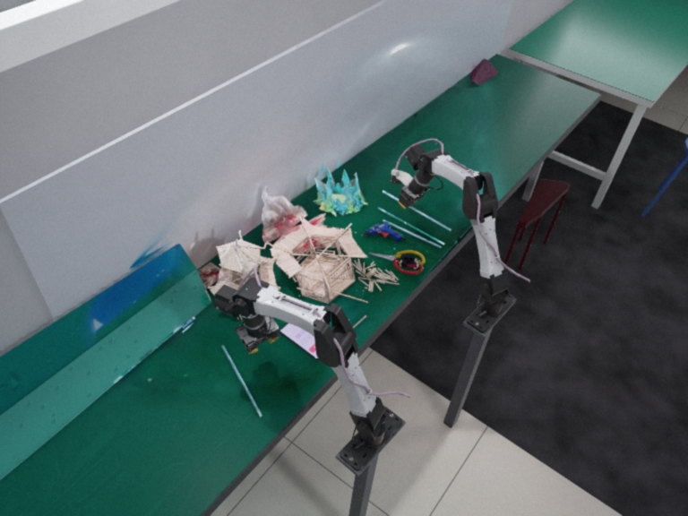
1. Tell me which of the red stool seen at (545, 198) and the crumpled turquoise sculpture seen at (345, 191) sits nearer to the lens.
the crumpled turquoise sculpture
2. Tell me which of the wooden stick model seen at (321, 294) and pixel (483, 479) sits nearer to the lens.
the wooden stick model seen at (321, 294)
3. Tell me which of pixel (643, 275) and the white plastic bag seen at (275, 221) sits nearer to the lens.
the white plastic bag seen at (275, 221)
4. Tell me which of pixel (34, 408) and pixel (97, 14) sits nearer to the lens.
pixel (97, 14)
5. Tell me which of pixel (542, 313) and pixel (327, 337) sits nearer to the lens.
pixel (327, 337)
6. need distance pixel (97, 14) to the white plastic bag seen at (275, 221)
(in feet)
3.4 ft
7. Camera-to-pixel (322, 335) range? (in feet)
4.6 ft
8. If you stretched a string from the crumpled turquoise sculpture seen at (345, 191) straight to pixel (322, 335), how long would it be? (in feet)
3.4 ft
